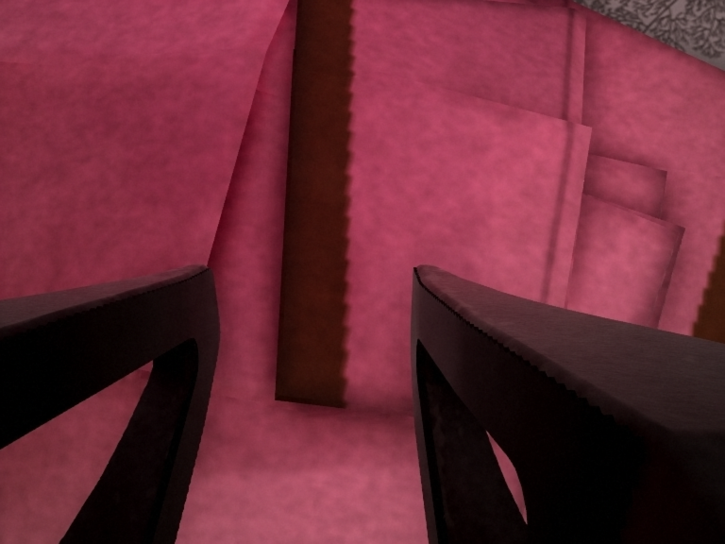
Need depth of the point at column 356, row 415 from the camera. Measure in inches. Answer: 5.0in
the depth at the point at column 514, row 55? Measure in inches. Answer: 6.0in
What depth would a depth sensor at the camera report for the point at column 503, row 263? Measure in inches. Answer: 5.1in
Please tell me the depth of the point at column 105, row 272 as seen from the camera. Measure in inches. Answer: 5.1in
Can you tell how far the point at column 28, row 262 is from the camera? Measure in inches. Answer: 5.3in
